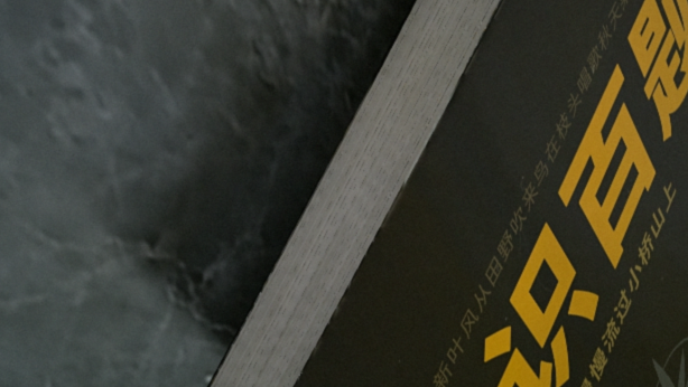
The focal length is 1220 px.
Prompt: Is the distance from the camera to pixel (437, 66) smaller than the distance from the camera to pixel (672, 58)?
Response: yep

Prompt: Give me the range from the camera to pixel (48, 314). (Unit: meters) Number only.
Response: 0.177

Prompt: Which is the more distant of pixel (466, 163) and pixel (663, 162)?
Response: pixel (663, 162)

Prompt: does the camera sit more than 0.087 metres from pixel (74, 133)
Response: yep

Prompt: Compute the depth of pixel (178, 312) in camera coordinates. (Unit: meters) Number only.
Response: 0.193

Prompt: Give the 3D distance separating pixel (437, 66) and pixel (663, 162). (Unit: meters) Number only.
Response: 0.069

